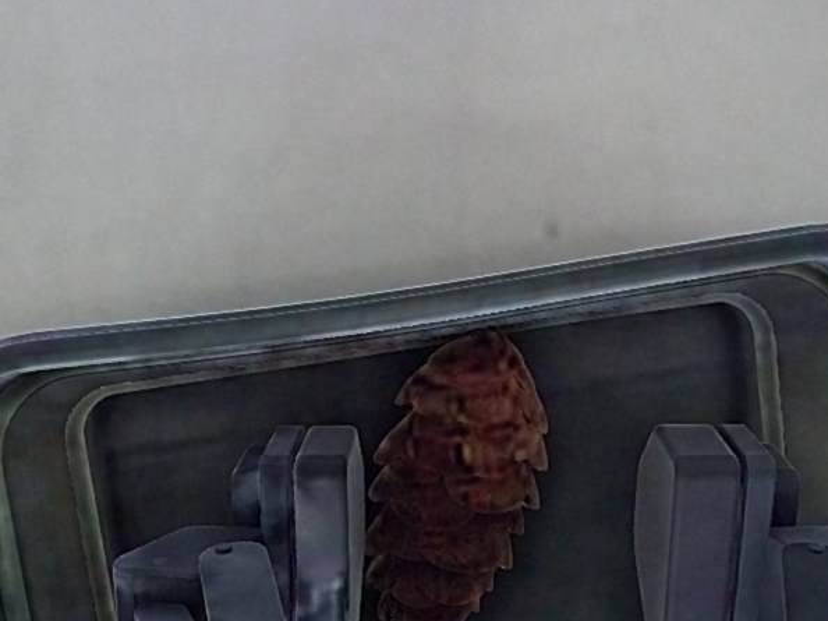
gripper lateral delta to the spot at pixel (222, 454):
0.059 meters to the left
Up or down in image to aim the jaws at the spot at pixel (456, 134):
up
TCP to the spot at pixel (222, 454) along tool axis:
0.022 meters
